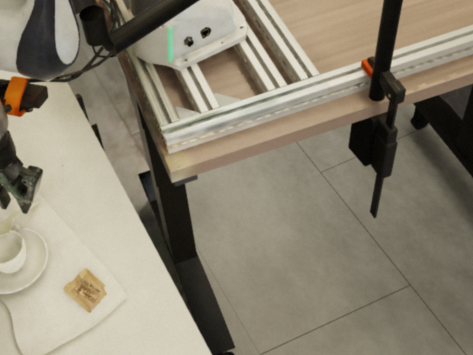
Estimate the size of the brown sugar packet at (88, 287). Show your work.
True size ≈ 4.8 cm
Opposite edges: (75, 301), (97, 278)
Size in the image = √((97 − 75)² + (301 − 278)²) = 32 px
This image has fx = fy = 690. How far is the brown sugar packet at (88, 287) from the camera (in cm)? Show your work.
Distance = focal length × true size ÷ size in the image = 690 × 4.8 ÷ 32 = 103.5 cm
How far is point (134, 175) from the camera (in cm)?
228.2
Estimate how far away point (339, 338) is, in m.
1.840
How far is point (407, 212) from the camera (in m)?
2.039
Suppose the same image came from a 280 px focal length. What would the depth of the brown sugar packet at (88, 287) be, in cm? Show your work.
Distance = focal length × true size ÷ size in the image = 280 × 4.8 ÷ 32 = 42.0 cm
